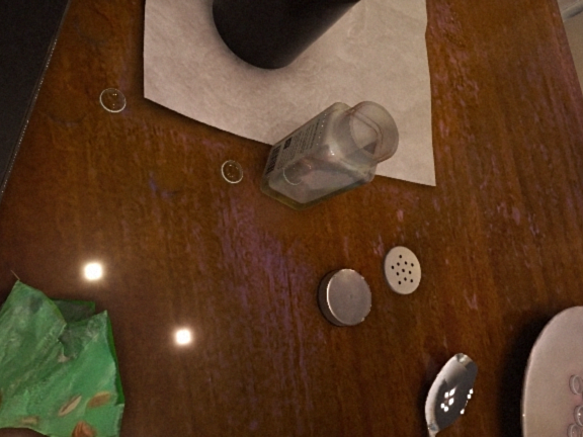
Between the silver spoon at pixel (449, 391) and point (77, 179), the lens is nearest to point (77, 179).
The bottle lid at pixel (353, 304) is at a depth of 38 cm.
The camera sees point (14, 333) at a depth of 25 cm.
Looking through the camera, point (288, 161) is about 34 cm away.
